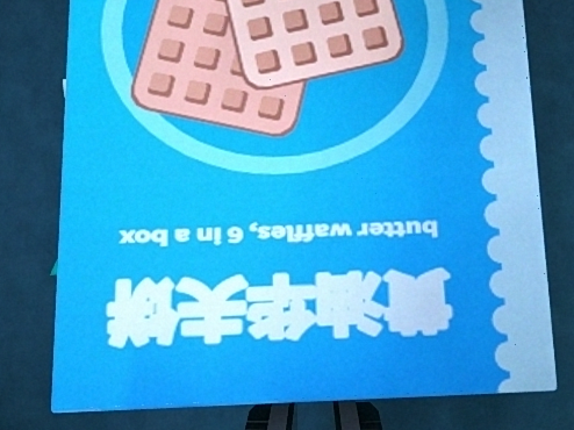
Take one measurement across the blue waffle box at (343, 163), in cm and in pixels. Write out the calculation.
Real span ≈ 13.6 cm
Endpoints: (62, 163), (536, 163)
Apparent span = 536 - 62 = 474 px
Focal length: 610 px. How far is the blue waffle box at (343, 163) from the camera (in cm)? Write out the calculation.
Distance from the camera = focal length * real span / apparent span = 610 * 13.6 / 474 = 17.5 cm
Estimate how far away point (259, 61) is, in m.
0.181
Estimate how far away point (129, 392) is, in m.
0.163
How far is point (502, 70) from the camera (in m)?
0.181
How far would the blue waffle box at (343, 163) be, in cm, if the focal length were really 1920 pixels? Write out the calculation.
Distance from the camera = focal length * real span / apparent span = 1920 * 13.6 / 474 = 55.1 cm
